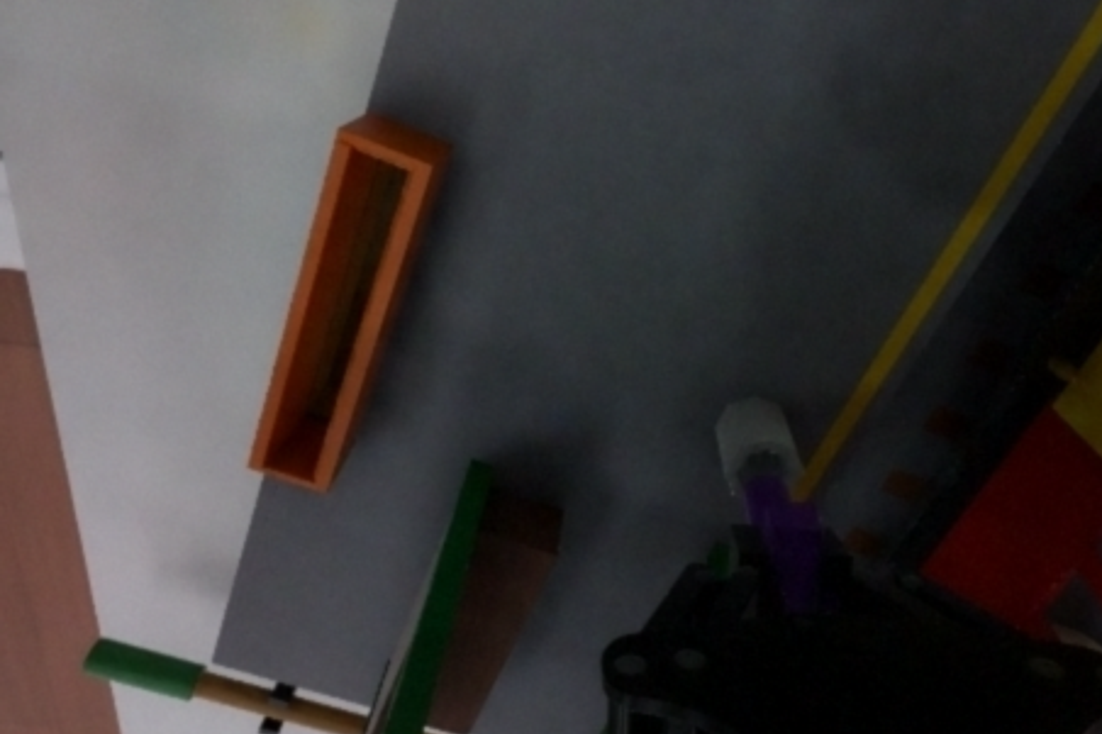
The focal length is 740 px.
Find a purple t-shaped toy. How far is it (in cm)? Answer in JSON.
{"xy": [791, 523], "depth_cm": 17.0}
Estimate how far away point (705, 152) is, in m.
0.20
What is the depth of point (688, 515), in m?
0.25
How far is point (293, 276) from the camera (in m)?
0.27
